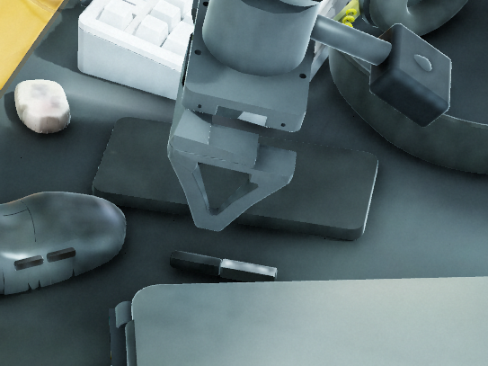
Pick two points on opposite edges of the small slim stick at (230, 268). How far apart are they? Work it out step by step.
Physical span ≈ 6.2 cm
Endpoints: (169, 258), (276, 277)
Apparent span = √((276 − 169)² + (277 − 258)²) = 109 px
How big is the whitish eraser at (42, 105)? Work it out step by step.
Physical span ≈ 3.1 cm
Endpoints: (17, 110), (67, 102)
Apparent span = √((67 − 17)² + (110 − 102)²) = 51 px
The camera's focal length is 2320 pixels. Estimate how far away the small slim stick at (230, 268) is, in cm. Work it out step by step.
Depth = focal length × physical span ÷ apparent span = 2320 × 6.2 ÷ 109 = 132.0 cm
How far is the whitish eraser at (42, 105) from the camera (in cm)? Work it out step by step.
Depth = focal length × physical span ÷ apparent span = 2320 × 3.1 ÷ 51 = 141.0 cm
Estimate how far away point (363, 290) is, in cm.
126.7
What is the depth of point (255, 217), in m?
1.351
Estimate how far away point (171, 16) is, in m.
1.449
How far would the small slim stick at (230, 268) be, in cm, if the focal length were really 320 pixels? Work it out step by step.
Depth = focal length × physical span ÷ apparent span = 320 × 6.2 ÷ 109 = 18.2 cm
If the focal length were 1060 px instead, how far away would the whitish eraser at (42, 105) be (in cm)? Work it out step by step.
Depth = focal length × physical span ÷ apparent span = 1060 × 3.1 ÷ 51 = 64.4 cm
